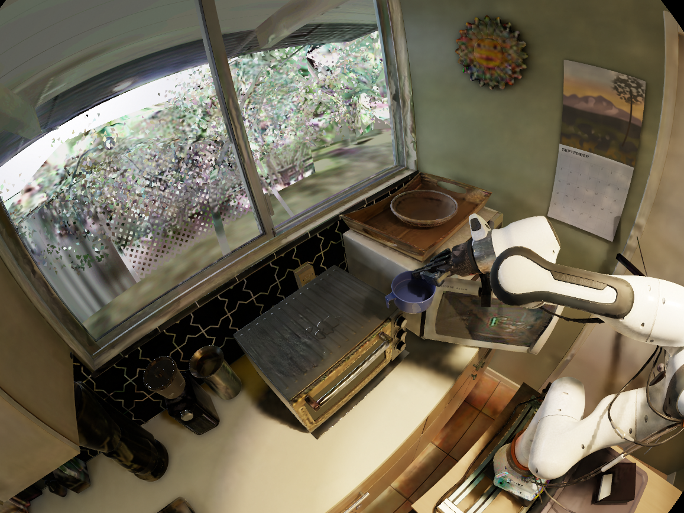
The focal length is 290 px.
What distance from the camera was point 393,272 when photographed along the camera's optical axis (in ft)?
3.000

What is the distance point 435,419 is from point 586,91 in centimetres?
132.7

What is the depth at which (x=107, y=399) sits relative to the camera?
65.8 centimetres

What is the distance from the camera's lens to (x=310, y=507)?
1.874 feet

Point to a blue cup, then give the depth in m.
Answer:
(421, 294), 0.679 m

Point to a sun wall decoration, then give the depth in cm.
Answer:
[500,49], 73.0 cm

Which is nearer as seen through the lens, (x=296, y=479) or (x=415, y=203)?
(x=296, y=479)

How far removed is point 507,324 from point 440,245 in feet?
1.095

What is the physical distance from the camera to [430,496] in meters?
0.654

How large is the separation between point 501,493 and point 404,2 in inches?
73.52

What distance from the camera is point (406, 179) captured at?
134.2 cm

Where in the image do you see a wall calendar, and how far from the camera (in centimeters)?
(600, 109), 59.5 centimeters

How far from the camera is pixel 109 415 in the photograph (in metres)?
0.546

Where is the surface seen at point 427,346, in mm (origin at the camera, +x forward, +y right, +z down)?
(961, 306, 316)

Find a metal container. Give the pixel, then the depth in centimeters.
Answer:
[221, 377], 81.4 centimeters

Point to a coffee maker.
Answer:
[120, 434]

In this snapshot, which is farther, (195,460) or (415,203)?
(415,203)

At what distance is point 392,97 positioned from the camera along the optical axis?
1.240m

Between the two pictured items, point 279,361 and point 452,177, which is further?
point 452,177

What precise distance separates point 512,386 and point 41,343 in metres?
2.299

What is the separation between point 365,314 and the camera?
797mm

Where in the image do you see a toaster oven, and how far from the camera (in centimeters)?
(342, 334), 74.9 centimeters

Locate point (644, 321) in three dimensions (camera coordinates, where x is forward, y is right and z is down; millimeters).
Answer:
(263, 471, 97)
